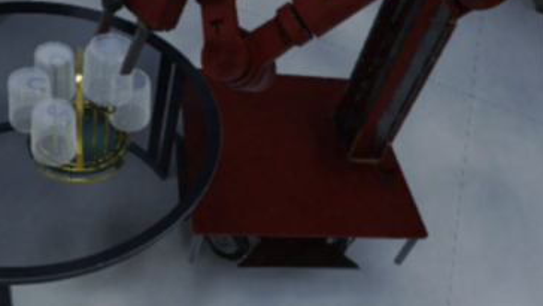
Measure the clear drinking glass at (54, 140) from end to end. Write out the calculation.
Actual span ≈ 11.6 cm
Opposite edges: (54, 98), (54, 165)
Apparent span = 165 - 98 = 67 px
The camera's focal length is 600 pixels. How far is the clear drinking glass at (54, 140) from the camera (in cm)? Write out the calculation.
Depth = focal length * actual span / apparent span = 600 * 11.6 / 67 = 103.9 cm
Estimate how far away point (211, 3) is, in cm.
79.8
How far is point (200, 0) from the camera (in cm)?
80.5
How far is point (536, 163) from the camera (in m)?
2.077
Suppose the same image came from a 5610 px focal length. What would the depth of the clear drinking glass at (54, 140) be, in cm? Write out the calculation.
Depth = focal length * actual span / apparent span = 5610 * 11.6 / 67 = 971.3 cm
